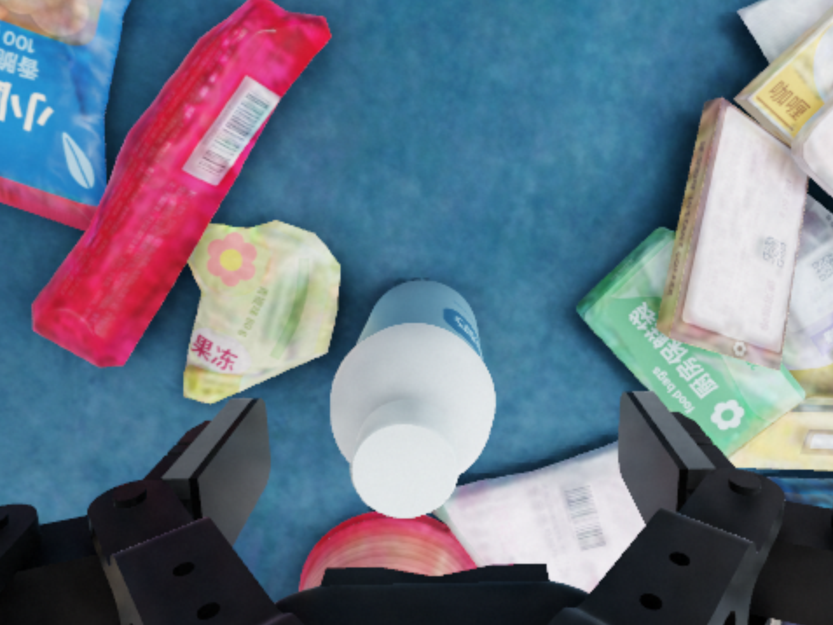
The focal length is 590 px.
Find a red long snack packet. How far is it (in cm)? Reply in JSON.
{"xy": [173, 206], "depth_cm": 29.6}
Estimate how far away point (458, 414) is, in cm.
21.8
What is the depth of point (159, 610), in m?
0.07
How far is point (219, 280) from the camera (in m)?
0.33
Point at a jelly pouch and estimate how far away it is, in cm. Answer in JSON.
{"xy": [282, 264], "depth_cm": 32.6}
